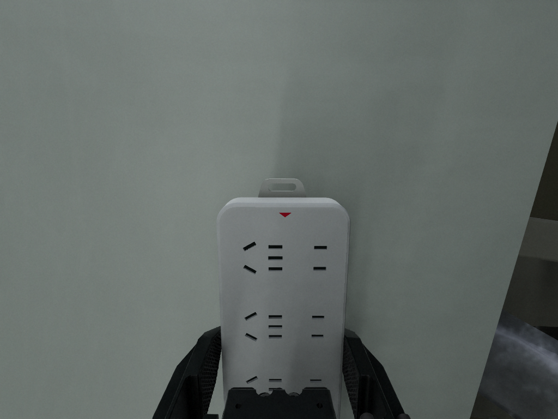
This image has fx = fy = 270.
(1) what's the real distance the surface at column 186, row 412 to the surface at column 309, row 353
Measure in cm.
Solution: 6.6cm.
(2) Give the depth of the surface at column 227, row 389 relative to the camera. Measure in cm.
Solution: 15.4cm.
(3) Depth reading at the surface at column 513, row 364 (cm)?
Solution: 27.7cm.
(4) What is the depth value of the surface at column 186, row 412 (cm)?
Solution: 11.8cm.
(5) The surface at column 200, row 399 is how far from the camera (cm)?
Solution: 12.2cm.
